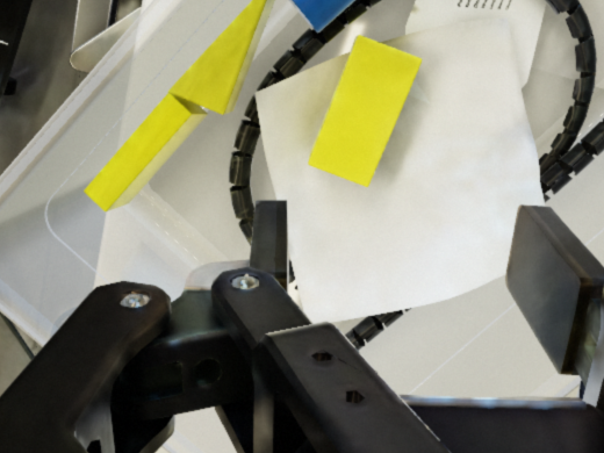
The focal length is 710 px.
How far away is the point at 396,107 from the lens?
311 millimetres

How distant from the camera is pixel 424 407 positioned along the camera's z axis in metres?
0.099

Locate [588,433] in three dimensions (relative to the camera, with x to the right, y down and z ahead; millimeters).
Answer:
(38, 27, 95)

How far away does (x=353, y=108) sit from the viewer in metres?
0.311

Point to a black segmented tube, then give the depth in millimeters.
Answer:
(559, 2), 317 millimeters

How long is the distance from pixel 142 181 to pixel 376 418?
0.263 m

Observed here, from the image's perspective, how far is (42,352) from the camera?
101 millimetres

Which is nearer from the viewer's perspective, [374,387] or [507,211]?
[374,387]

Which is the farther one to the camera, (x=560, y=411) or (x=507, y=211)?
(x=507, y=211)

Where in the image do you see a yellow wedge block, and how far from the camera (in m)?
(207, 81), 0.303 m

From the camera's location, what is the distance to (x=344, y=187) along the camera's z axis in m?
0.350

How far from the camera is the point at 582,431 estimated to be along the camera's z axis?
96 mm

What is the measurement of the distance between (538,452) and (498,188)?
25.7cm

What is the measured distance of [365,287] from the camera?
1.145 ft

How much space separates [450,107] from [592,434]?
25.9cm

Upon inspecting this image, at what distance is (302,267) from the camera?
13.73 inches

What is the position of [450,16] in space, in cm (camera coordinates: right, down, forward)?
(6.7, -9.6, 32.7)

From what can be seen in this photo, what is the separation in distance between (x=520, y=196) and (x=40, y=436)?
282 millimetres
